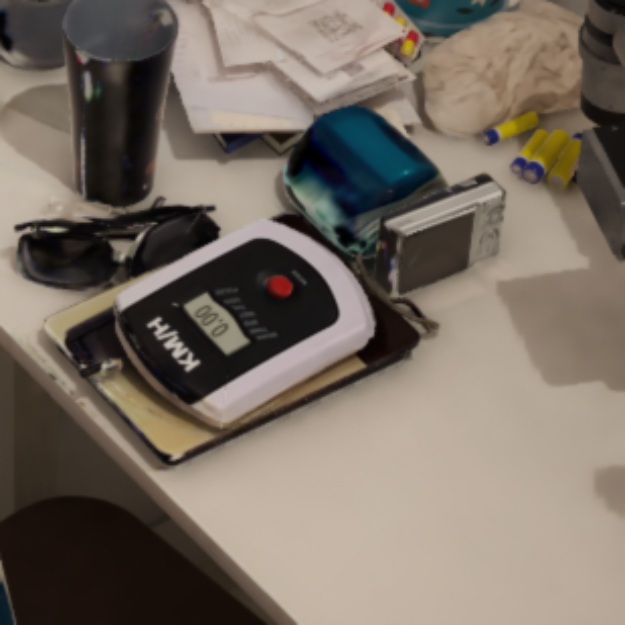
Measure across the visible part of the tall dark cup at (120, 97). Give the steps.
Real span ≈ 6.4 cm
Endpoints: (69, 97), (165, 97)
Apparent span = 165 − 69 = 96 px
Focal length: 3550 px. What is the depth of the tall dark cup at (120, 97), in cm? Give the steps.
Distance from the camera = focal length × real span ÷ apparent span = 3550 × 6.4 ÷ 96 = 236.7 cm
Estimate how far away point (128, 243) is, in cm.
238.1
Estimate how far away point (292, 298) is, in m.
2.266
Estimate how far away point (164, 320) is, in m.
2.240
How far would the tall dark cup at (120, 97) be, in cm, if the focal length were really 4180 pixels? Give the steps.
Distance from the camera = focal length × real span ÷ apparent span = 4180 × 6.4 ÷ 96 = 278.7 cm
